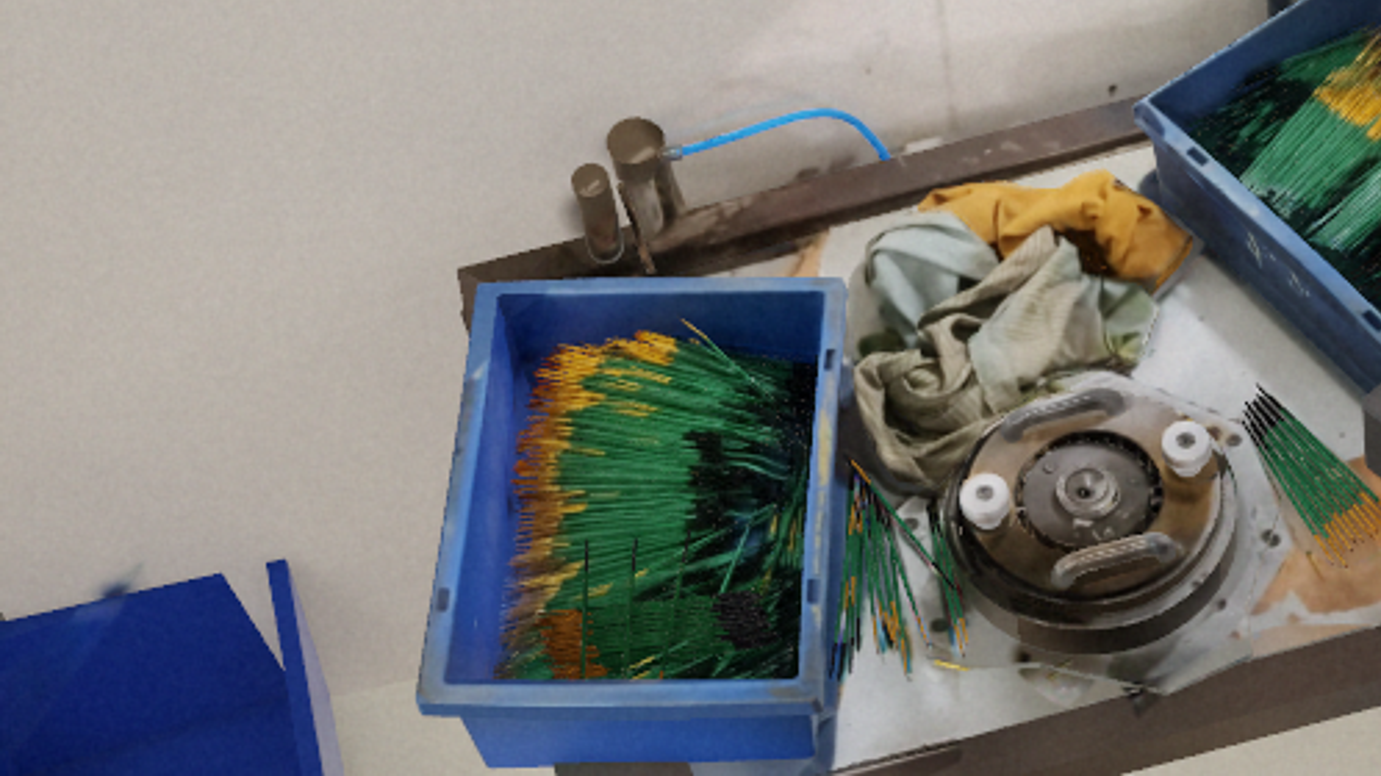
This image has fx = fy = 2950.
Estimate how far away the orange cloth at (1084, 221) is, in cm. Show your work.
Real size ~ 23.8 cm
Edges: (941, 188), (1192, 247)
Size in the image = sqrt((1192 - 941)**2 + (247 - 188)**2) = 258 px
Depth = focal length * real size / size in the image = 2950 * 23.8 / 258 = 272.1 cm
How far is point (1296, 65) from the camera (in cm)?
271.7
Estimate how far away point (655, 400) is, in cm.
255.2
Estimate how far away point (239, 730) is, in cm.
336.2
